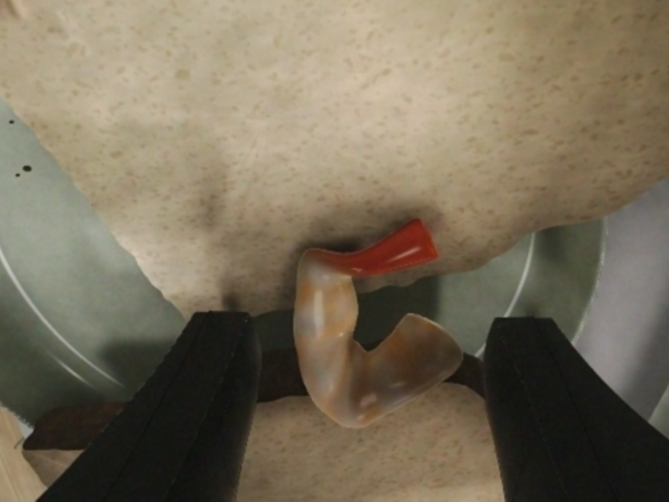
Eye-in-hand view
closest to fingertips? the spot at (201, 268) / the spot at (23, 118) the spot at (201, 268)
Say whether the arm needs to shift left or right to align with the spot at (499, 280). right
